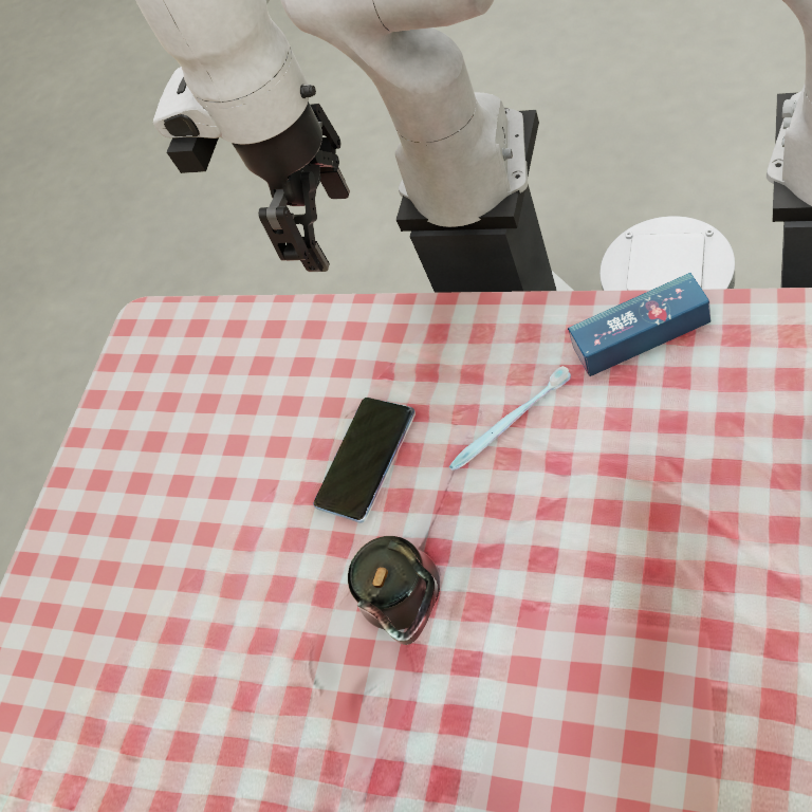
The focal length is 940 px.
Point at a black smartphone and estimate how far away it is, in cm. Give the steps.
Position in the image: (363, 481)
Edges: (337, 515), (390, 402)
Size in pixels = √((390 - 337)² + (515 - 402)²) = 125 px
Physical size ≈ 15.7 cm
Depth = focal length × physical size / size in pixels = 940 × 15.7 / 125 = 118.1 cm
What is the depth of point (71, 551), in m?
1.191
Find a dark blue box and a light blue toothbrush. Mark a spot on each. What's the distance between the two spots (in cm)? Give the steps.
Dark blue box: pixel (645, 323), depth ≈ 109.6 cm
Light blue toothbrush: pixel (473, 449), depth ≈ 110.9 cm
Gap across the image ≈ 24.9 cm
Depth gap = 110.9 - 109.6 = 1.3 cm
Straight-line distance = √(gap across the image² + depth gap²) = √(24.9² + 1.3²) = 24.9 cm
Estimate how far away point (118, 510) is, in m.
1.206
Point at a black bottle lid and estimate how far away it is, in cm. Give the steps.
Position in the image: (399, 573)
Edges: (369, 621), (418, 549)
Size in pixels = √((418 - 369)² + (621 - 549)²) = 87 px
Physical size ≈ 9.8 cm
Depth = focal length × physical size / size in pixels = 940 × 9.8 / 87 = 105.9 cm
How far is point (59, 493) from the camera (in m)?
1.245
